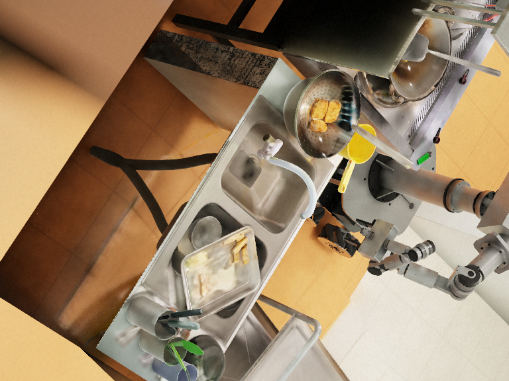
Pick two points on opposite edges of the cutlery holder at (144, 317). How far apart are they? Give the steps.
Real size: about 9.7 cm
Edge pixels: (145, 330), (159, 304)
Size in the image = sqrt((159 - 145)^2 + (330 - 304)^2) = 30 px
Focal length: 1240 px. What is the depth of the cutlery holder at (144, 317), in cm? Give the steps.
Distance = focal length * real size / size in the image = 1240 * 9.7 / 30 = 400.9 cm
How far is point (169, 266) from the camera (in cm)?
418.8
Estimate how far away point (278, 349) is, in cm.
456.7
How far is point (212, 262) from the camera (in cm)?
431.5
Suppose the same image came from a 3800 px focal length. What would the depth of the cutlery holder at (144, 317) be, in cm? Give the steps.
Distance = focal length * real size / size in the image = 3800 * 9.7 / 30 = 1228.7 cm
